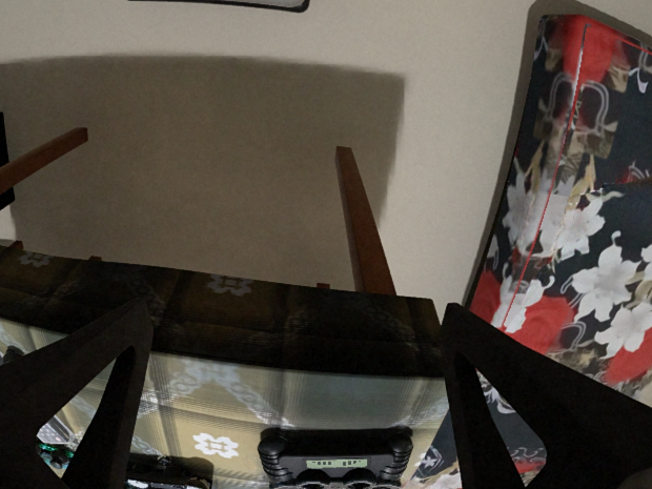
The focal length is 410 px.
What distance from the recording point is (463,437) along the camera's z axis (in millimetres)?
97

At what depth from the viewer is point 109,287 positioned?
397 mm

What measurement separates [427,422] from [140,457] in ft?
1.14

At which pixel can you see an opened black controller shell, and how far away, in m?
(161, 479), 0.405 m

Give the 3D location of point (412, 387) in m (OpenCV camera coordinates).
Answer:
(0.082, 0.133, 0.360)

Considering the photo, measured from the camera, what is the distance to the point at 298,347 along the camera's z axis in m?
0.38

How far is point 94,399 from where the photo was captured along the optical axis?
37.1cm

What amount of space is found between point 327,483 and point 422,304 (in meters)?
0.22

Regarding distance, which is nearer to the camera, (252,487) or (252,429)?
(252,429)

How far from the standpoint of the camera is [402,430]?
39.4 cm

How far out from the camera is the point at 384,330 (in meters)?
0.41

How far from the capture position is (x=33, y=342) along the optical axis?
33.2 cm

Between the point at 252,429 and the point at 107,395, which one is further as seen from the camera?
the point at 252,429

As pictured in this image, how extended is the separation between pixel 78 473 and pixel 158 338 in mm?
290

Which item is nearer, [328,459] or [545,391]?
[545,391]

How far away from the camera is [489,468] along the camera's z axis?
0.09 m

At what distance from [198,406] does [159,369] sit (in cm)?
5.9

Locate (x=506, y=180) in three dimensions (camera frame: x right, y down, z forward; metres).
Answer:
(0.571, -0.198, 1.194)
